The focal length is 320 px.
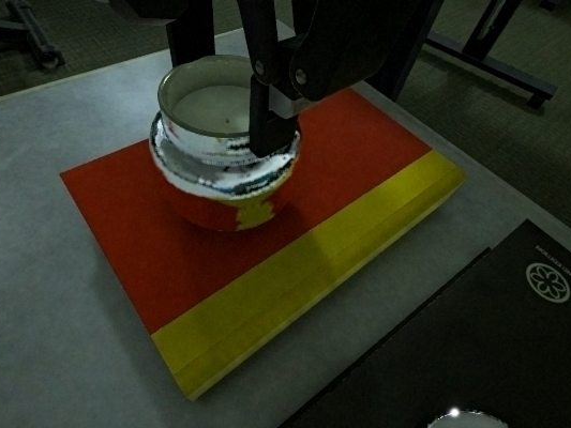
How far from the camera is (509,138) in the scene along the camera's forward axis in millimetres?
1083

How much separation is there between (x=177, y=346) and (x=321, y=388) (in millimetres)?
92

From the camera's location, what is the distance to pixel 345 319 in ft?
0.722

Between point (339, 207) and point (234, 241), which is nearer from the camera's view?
point (234, 241)

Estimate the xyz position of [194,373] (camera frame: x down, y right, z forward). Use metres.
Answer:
(0.076, -0.044, 0.154)

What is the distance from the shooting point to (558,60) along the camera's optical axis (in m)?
1.432

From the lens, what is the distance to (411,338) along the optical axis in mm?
172

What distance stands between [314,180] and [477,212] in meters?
0.159

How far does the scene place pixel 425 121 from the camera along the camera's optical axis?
1.084 m

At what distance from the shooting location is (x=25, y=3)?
112.4 centimetres

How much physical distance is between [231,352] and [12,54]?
1.369 metres

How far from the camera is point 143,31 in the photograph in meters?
1.198

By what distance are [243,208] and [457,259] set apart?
18.8 cm

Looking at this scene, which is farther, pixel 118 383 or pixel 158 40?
pixel 158 40

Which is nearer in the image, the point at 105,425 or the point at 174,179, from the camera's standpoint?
the point at 174,179

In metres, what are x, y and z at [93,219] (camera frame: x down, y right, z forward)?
(0.004, -0.116, 0.192)

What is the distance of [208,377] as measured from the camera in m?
0.157

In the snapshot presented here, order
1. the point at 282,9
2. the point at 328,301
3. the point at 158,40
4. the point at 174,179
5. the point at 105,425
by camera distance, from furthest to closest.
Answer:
1. the point at 282,9
2. the point at 158,40
3. the point at 328,301
4. the point at 105,425
5. the point at 174,179

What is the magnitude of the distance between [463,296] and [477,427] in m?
0.068

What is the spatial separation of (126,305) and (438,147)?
0.312m

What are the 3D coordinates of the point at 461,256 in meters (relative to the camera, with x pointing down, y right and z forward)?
(0.033, 0.138, 0.260)

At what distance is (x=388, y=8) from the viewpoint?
0.075 m

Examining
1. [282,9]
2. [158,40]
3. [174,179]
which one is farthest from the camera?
[282,9]
